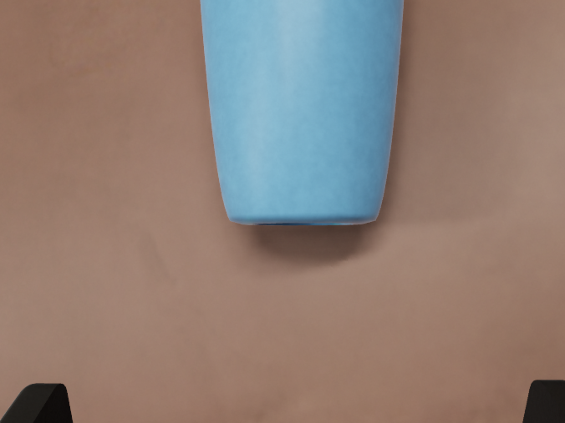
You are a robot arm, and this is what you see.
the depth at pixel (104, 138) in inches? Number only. 10
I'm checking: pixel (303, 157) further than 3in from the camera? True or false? True
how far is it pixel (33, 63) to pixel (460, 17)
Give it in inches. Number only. 8
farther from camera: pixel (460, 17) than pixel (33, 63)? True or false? False
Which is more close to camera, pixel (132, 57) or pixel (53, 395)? pixel (53, 395)
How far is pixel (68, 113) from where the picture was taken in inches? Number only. 10
